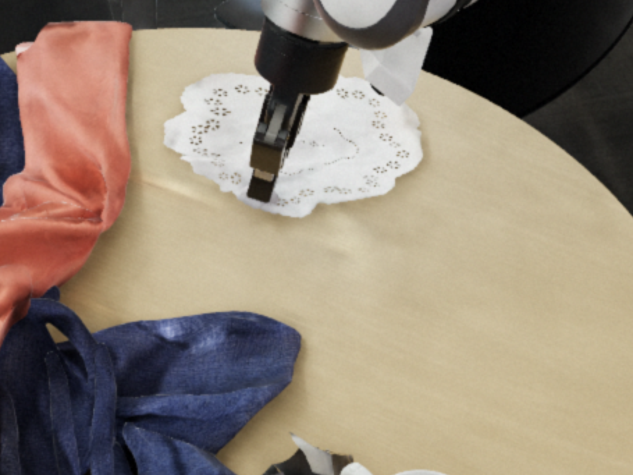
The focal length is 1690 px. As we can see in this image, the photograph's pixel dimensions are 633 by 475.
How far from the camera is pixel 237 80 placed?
166.3 centimetres

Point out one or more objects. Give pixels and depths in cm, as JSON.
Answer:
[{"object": "white scalloped paper placemat", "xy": [317, 117], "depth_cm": 162.3}]

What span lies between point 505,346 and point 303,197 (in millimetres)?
230

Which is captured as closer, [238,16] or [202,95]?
[202,95]

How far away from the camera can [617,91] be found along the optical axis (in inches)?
107.69

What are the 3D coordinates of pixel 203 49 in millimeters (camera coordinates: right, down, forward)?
(-114, -190, 1706)

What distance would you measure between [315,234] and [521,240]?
188 millimetres

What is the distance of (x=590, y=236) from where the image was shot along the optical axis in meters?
1.543

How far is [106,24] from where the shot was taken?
1719mm

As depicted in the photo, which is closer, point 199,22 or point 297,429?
point 297,429

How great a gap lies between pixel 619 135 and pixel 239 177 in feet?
4.132

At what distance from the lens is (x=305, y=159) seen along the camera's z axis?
5.197 ft

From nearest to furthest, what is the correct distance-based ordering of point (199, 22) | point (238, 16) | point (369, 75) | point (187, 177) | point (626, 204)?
point (369, 75), point (187, 177), point (238, 16), point (626, 204), point (199, 22)

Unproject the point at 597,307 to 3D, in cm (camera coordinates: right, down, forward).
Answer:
(24.8, 6.1, 148.5)

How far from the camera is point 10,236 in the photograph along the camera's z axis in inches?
55.96

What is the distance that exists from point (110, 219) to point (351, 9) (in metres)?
0.365

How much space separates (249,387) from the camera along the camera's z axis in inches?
53.99

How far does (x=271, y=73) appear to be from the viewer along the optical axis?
1.421 m
